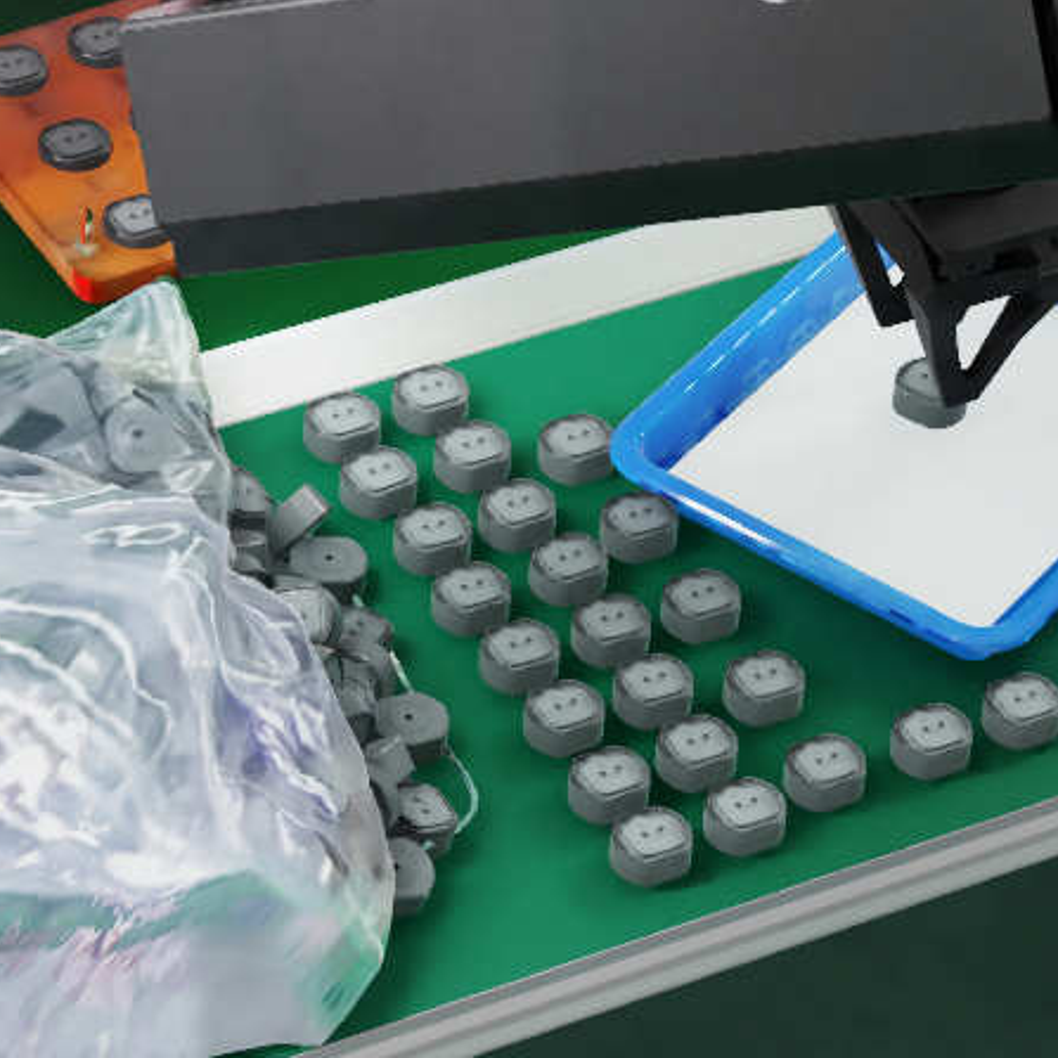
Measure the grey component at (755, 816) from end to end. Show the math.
True size ≈ 2.8 cm
Edges: (703, 816), (785, 816)
Size in the image = 785 − 703 = 82 px
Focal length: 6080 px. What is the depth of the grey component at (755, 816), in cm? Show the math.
Distance = focal length × true size ÷ size in the image = 6080 × 2.8 ÷ 82 = 207.6 cm
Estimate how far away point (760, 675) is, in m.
2.131
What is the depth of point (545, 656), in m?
2.131
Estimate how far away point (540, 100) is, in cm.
181.5
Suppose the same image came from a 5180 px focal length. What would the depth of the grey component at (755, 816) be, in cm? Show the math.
Distance = focal length × true size ÷ size in the image = 5180 × 2.8 ÷ 82 = 176.9 cm
